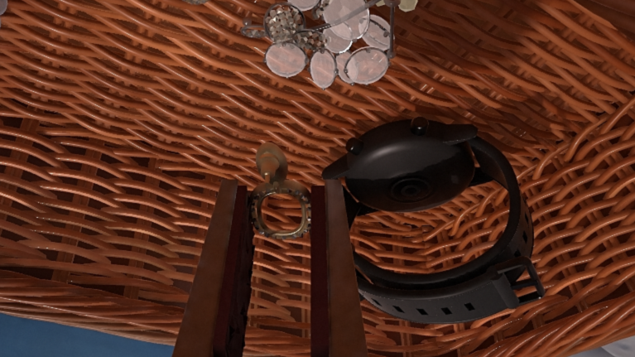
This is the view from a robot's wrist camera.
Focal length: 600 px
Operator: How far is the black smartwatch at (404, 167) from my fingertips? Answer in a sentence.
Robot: It measures 7.2 cm.
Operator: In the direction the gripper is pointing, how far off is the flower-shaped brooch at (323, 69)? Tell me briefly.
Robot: Around 4.3 cm forward.
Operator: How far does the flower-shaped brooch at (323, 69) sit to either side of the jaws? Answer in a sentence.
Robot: My estimate is 1.0 cm right.
